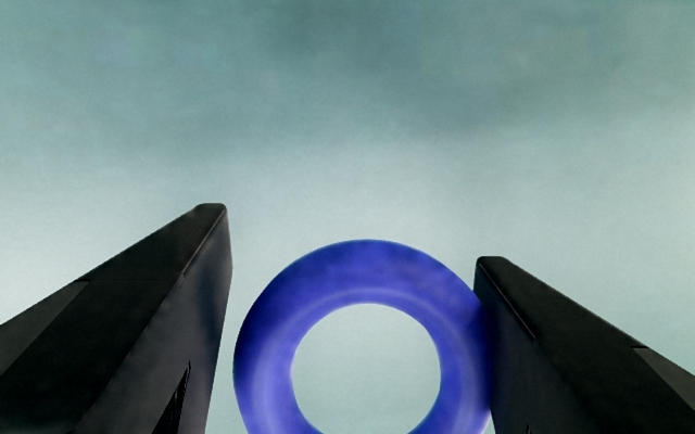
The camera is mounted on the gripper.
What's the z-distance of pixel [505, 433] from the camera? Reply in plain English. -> I'd estimate 9.1cm.
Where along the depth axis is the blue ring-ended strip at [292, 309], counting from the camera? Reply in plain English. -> Roughly 8.8cm from the viewpoint.
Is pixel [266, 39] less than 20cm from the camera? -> Yes.
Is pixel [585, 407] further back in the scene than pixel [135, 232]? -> No.
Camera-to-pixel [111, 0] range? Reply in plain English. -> Approximately 11.9cm.
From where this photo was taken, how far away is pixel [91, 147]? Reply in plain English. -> Close to 13.2cm.
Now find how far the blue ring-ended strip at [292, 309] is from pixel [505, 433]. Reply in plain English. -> Looks like 3.1cm.
